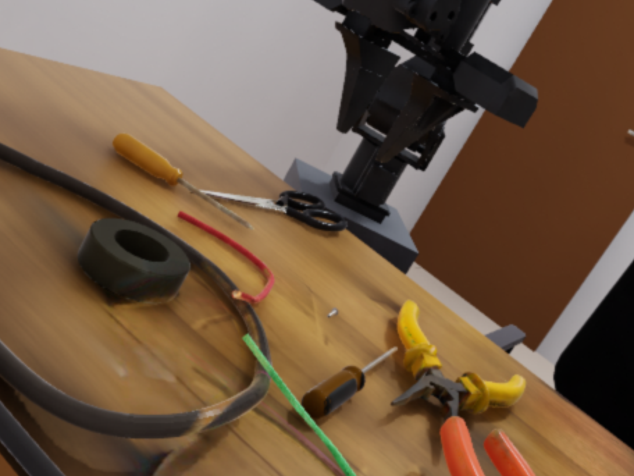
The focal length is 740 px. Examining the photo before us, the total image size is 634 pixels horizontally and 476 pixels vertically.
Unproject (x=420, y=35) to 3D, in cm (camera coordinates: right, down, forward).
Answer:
(7.4, -14.4, 52.4)

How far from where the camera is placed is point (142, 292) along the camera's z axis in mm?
402

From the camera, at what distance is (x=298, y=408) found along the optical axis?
0.37 metres

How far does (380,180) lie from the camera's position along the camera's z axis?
2.576 feet

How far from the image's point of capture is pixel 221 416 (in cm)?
30.6

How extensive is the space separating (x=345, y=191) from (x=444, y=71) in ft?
0.98

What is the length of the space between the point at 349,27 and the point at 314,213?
19.4cm

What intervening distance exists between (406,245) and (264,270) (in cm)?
29.9

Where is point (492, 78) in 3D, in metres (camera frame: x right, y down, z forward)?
(0.112, -0.101, 0.464)

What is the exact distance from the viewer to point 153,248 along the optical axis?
1.436ft

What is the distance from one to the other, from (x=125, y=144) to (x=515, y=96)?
0.962ft

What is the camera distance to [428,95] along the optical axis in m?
0.50

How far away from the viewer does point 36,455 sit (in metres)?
0.26

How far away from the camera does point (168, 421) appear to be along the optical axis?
290 mm
